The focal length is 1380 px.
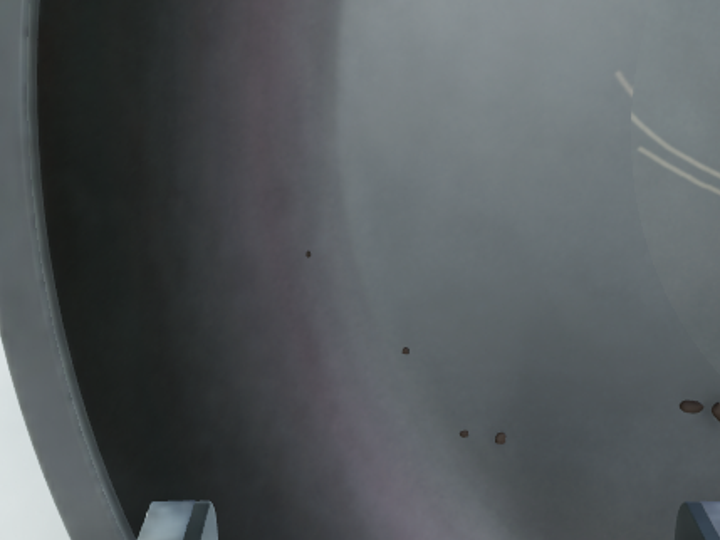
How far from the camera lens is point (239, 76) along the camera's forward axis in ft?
0.695

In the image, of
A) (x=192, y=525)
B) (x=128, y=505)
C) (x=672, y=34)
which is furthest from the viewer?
(x=672, y=34)

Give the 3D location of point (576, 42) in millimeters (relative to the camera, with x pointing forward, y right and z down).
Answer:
(217, 34, -36)

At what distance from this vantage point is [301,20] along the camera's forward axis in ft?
0.704

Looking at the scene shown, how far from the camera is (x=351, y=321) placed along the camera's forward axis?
0.756 feet

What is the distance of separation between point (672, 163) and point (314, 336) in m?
0.065

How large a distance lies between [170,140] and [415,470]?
73mm

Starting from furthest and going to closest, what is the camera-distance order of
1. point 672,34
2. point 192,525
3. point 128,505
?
point 672,34 > point 128,505 > point 192,525

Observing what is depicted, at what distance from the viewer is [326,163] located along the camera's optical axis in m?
0.223

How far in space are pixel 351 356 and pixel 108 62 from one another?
0.069 meters

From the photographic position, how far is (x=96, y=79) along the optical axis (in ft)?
0.604

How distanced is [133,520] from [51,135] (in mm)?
53

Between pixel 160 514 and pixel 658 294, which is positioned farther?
pixel 658 294

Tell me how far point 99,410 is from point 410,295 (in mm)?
64

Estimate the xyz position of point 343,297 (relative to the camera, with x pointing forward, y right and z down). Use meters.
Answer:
(0.229, -0.003, 0.005)

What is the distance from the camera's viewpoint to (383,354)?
0.233m

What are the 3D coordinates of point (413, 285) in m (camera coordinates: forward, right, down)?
(0.229, 0.009, 0.003)

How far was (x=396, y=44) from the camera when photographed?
21.7 cm

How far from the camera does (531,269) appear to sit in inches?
8.98

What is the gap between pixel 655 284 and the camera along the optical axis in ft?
0.749

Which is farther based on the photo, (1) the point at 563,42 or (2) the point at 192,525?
(1) the point at 563,42

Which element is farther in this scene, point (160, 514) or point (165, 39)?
point (165, 39)
